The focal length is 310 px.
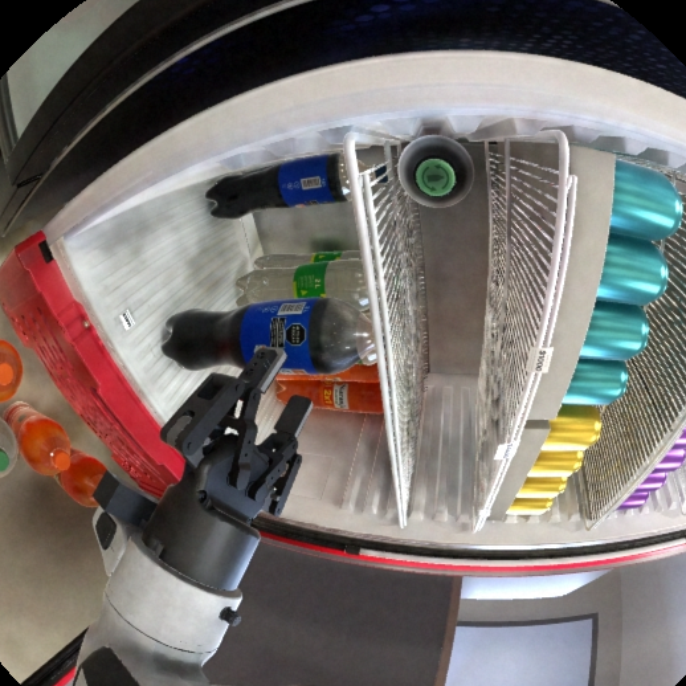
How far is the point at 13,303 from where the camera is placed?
307 mm

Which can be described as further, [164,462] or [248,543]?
[164,462]

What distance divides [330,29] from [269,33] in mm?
55

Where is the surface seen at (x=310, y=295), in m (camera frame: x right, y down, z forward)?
(-0.056, -0.082, 0.538)

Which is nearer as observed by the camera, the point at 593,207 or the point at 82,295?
the point at 593,207

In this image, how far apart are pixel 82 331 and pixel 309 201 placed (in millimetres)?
387

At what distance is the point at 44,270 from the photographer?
0.26 m

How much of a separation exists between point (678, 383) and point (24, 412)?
1032 millimetres

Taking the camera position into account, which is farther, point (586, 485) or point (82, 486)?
point (586, 485)

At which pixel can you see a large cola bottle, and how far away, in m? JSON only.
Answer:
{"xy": [196, 337], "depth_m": 0.391}

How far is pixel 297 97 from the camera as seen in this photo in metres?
0.14

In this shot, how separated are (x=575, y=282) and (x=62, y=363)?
67.1cm

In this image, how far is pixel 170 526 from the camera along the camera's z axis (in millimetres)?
143

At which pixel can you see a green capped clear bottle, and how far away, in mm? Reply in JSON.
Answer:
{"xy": [8, 444], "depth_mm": 244}

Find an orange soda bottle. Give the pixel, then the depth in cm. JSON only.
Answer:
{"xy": [1, 351], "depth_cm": 25.4}

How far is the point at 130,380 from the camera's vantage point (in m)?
0.39

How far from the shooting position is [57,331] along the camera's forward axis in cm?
30.9

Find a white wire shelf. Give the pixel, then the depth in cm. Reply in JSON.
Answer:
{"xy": [399, 383], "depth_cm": 34.8}

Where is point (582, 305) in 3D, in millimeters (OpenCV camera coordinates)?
(196, -36, 205)

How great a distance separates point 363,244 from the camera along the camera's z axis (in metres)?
0.20

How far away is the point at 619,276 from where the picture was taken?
0.596ft
